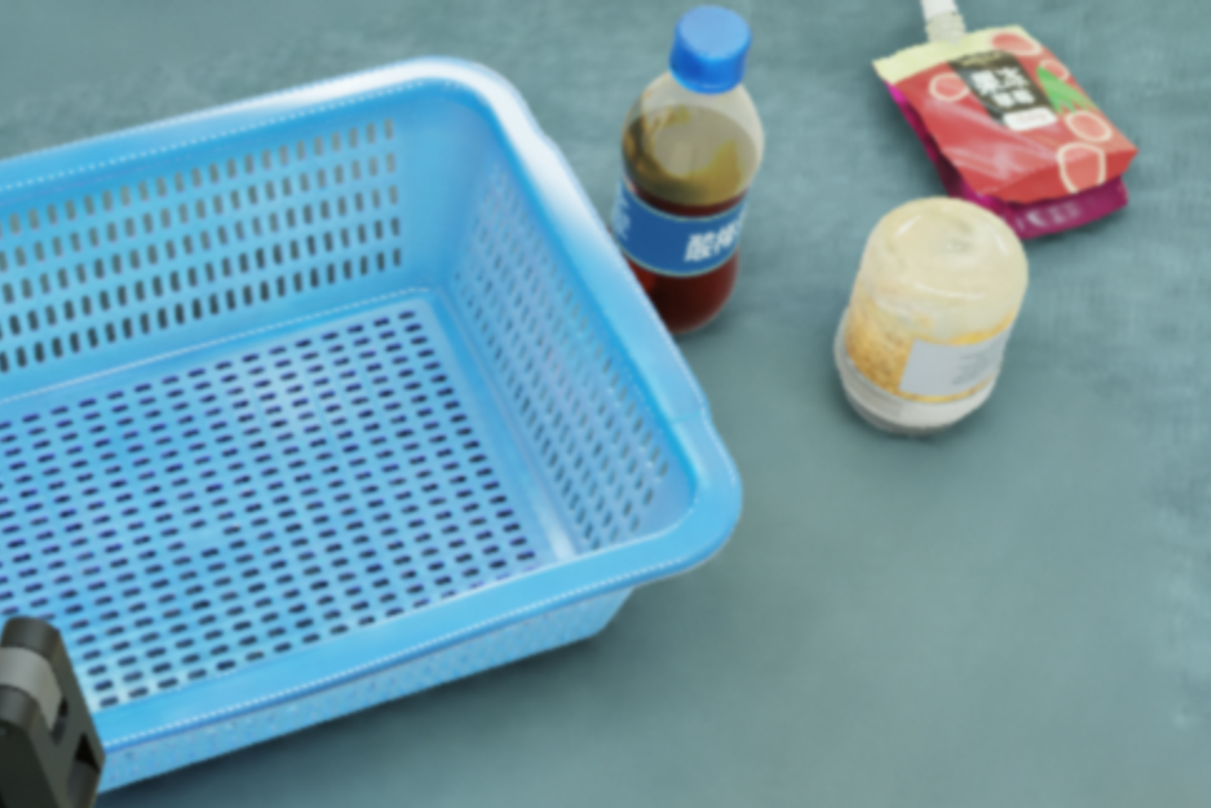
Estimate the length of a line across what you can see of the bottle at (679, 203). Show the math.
Actual span ≈ 5.3 cm
Edges: (617, 191), (742, 216)
Span in the image = √((742 − 617)² + (216 − 191)²) = 127 px
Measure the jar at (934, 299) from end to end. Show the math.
Actual span ≈ 8.4 cm
Edges: (902, 397), (967, 202)
Span in the image = √((967 − 902)² + (397 − 202)²) = 206 px
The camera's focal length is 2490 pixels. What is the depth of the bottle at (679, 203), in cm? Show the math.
Depth = focal length × actual span ÷ span in the image = 2490 × 5.3 ÷ 127 = 103.9 cm
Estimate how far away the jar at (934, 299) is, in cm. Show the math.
Depth = focal length × actual span ÷ span in the image = 2490 × 8.4 ÷ 206 = 101.5 cm
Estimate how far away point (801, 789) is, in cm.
96.6
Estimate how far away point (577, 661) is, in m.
0.99
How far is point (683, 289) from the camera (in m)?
1.06
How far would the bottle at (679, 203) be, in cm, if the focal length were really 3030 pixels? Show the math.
Depth = focal length × actual span ÷ span in the image = 3030 × 5.3 ÷ 127 = 126.4 cm
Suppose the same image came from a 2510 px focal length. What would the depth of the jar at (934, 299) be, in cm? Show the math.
Depth = focal length × actual span ÷ span in the image = 2510 × 8.4 ÷ 206 = 102.3 cm
